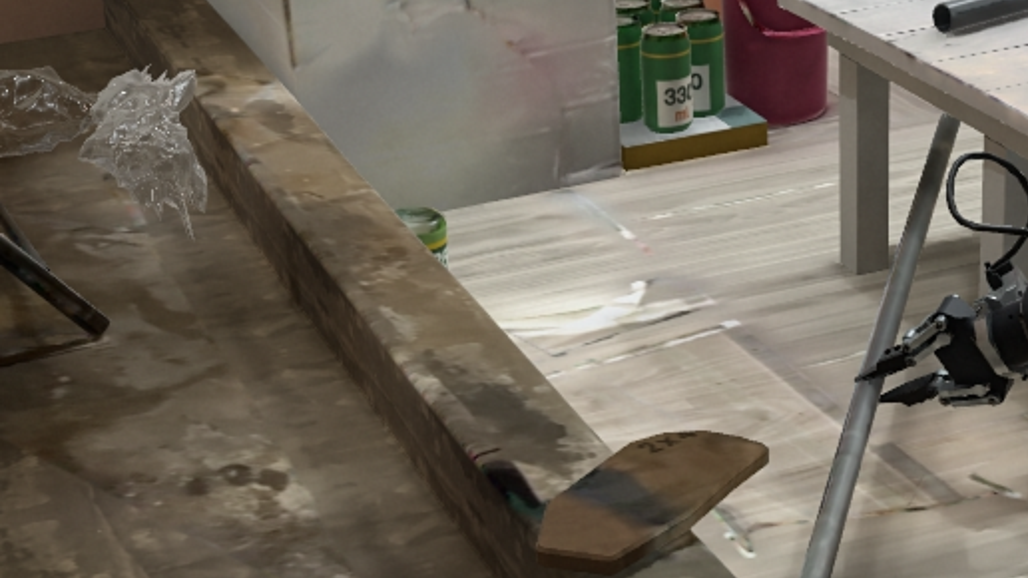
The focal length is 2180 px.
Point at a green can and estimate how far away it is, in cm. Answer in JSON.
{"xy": [676, 106], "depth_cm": 249.7}
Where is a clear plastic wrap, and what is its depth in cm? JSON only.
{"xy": [150, 168], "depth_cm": 213.1}
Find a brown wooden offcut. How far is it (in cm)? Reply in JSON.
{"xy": [628, 509], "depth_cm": 140.5}
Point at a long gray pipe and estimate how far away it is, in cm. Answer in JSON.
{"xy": [829, 515], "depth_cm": 161.6}
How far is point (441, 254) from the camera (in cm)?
203.3
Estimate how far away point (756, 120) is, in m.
2.542
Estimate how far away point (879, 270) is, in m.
2.203
